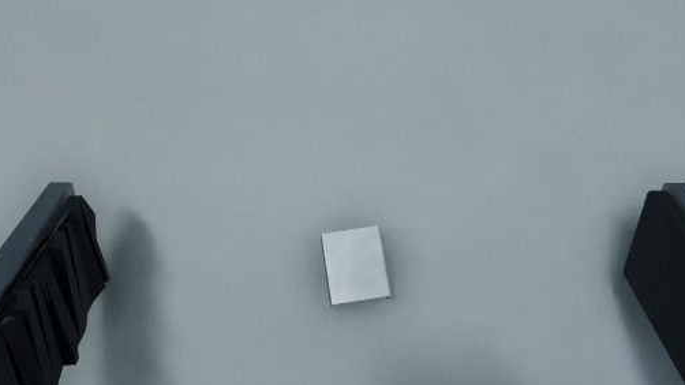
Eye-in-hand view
* **approach-axis distance from the gripper tips to point <423, 124>:** 0.034 metres
* **sideways move to point <284, 168>:** Left 0.016 metres
* **jaw tips to point <284, 168> forward along the approach axis:** 0.026 metres
